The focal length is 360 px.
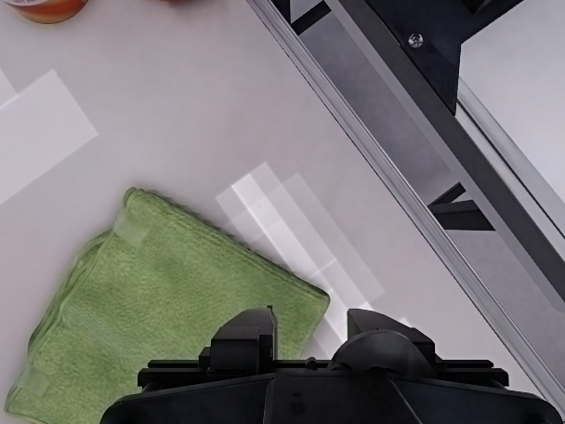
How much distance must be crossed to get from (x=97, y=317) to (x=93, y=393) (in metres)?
0.048

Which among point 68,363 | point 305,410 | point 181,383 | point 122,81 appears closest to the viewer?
point 305,410

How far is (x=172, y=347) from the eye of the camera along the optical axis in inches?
8.64

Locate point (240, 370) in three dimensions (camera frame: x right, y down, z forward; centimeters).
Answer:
(-1.1, 4.1, 9.4)

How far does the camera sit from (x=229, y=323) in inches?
4.57

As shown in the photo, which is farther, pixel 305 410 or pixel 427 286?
pixel 427 286

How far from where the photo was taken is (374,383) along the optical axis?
78 mm

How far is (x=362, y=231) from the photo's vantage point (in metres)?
0.235

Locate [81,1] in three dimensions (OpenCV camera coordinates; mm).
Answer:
(-137, -144, 244)

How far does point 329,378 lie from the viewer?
8.0 cm

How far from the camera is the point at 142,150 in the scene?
0.243 m

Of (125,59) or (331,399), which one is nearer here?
(331,399)

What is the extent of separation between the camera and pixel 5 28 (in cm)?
25.1

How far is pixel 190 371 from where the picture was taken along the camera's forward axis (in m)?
0.100

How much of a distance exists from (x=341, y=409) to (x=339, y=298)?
0.170 metres

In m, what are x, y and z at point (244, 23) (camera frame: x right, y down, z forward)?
(-0.025, -0.129, 0.243)

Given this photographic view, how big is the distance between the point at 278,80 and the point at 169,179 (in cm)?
9.9

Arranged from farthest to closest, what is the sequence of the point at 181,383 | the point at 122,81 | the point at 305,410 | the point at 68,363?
1. the point at 122,81
2. the point at 68,363
3. the point at 181,383
4. the point at 305,410

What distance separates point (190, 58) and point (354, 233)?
0.163 metres

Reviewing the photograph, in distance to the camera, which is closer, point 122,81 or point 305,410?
point 305,410

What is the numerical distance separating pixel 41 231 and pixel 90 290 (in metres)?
0.062

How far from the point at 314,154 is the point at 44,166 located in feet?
0.601

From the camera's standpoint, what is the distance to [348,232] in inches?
9.26
